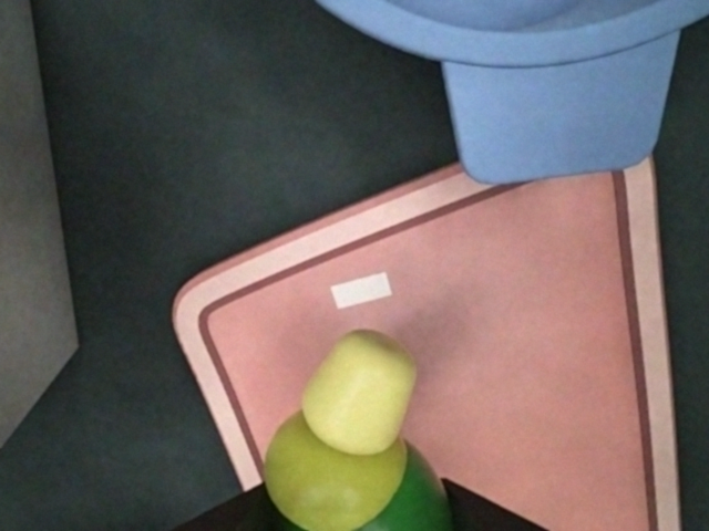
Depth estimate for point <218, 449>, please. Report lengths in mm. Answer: 164 millimetres
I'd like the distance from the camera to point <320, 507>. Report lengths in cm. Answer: 8.0 centimetres
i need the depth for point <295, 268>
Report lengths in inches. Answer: 5.1 inches
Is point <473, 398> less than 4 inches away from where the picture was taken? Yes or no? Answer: No
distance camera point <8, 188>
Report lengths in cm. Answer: 11.7 centimetres
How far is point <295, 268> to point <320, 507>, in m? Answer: 0.067 metres
